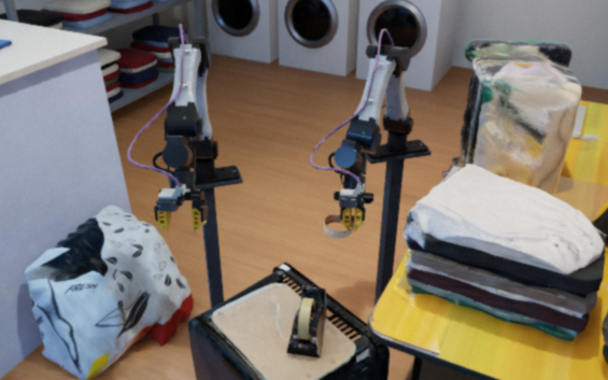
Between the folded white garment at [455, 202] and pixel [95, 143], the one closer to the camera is the folded white garment at [455, 202].
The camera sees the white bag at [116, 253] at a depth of 2.00 m.
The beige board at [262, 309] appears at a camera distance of 1.44 m.
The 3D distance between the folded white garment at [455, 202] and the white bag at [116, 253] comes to 1.25 m.
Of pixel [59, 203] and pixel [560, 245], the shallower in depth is pixel [560, 245].
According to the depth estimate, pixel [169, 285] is 2.12 m from the camera.
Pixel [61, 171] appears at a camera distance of 2.01 m.
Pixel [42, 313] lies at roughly 1.92 m from the camera.
